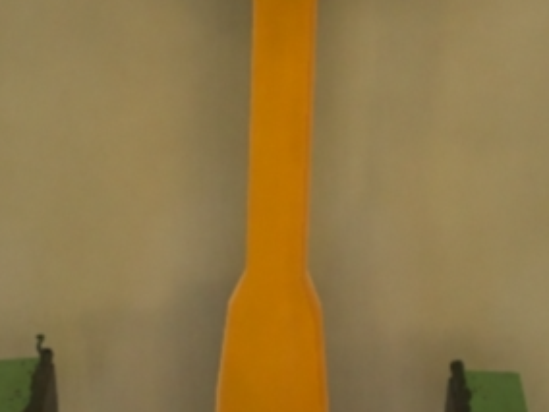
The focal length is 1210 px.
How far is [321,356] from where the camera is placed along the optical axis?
14.2 centimetres

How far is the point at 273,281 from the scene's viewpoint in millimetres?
135

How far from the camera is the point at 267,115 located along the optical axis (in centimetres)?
12.6

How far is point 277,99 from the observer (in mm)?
124
